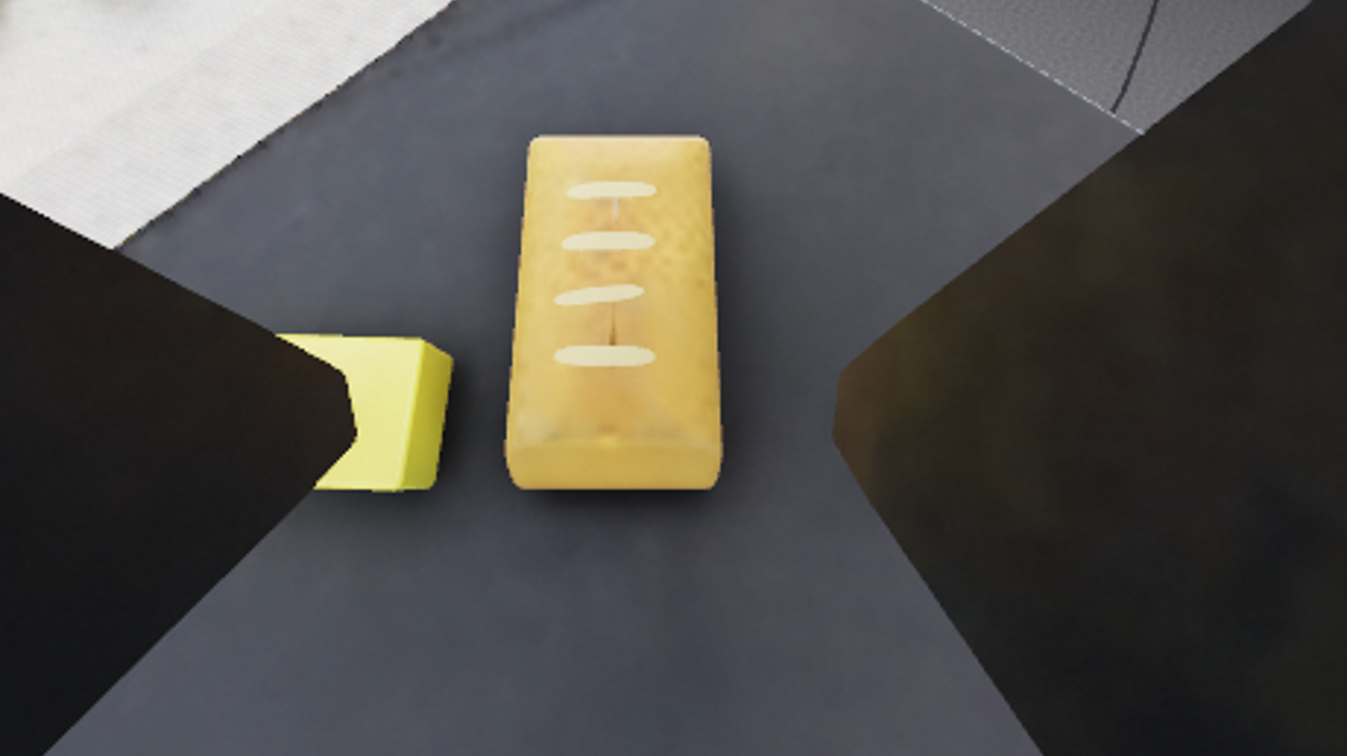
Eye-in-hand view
Quick check: width of the orange brown bread? (in cm)
around 4.7 centimetres
